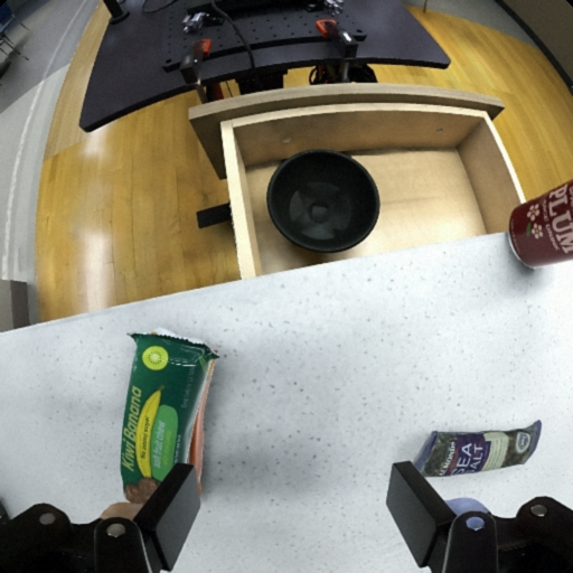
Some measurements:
What's the z-distance of the black bowl near x=330, y=190 from the camera (centimeters)? -> 32.5 centimeters.
Say the depth of the surface at x=265, y=151. In centimeters, please. -> 32.4 centimeters.
Find the depth of the surface at x=88, y=413. In centimeters, please. -> 17.3 centimeters.
how far away is the purple snack bar near x=503, y=445 from the camera in this shot
In centimeters, please. -> 15.0 centimeters.
How far is the green snack bar near x=167, y=392 from me, looking through this camera (centimeters)? -> 12.6 centimeters.
